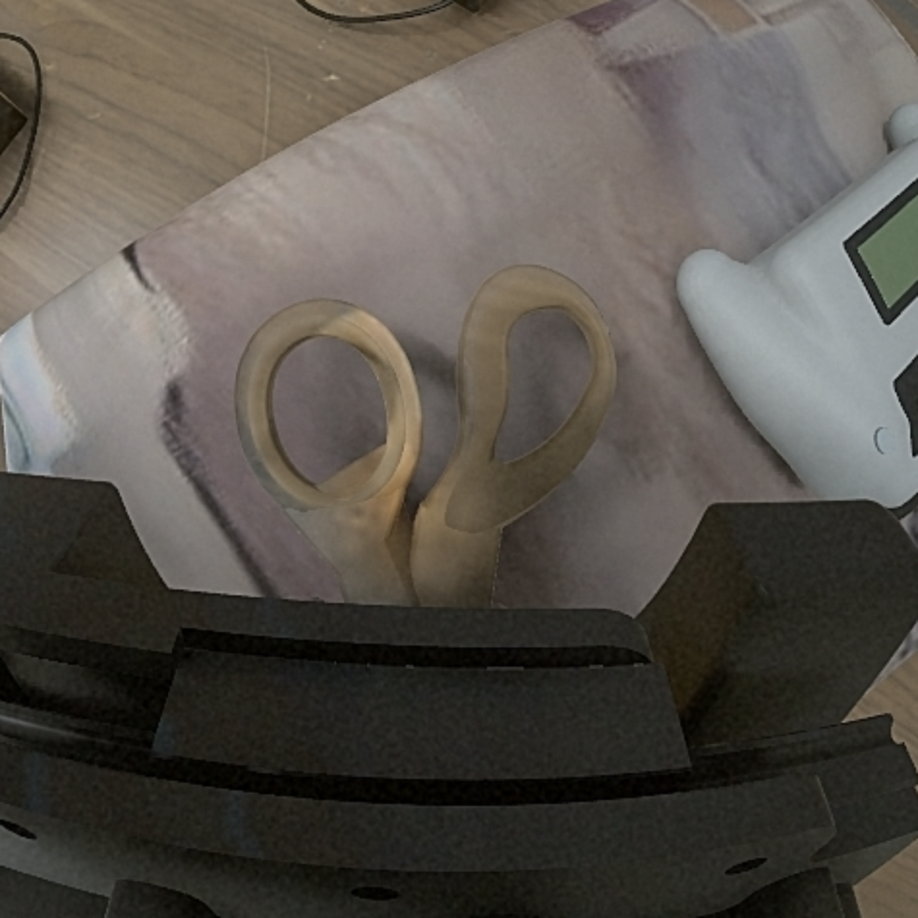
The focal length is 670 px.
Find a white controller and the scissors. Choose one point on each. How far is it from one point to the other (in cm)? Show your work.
White controller: pixel (884, 383), depth ≈ 15.1 cm
Scissors: pixel (364, 505), depth ≈ 14.7 cm
Gap across the image ≈ 14.6 cm
Depth gap = 15.1 − 14.7 = 0.4 cm
Total distance = √(gap across the image² + depth gap²) = √(14.6² + 0.4²) = 14.6 cm
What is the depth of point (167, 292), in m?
0.196
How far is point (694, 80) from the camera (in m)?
0.201
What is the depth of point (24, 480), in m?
0.048
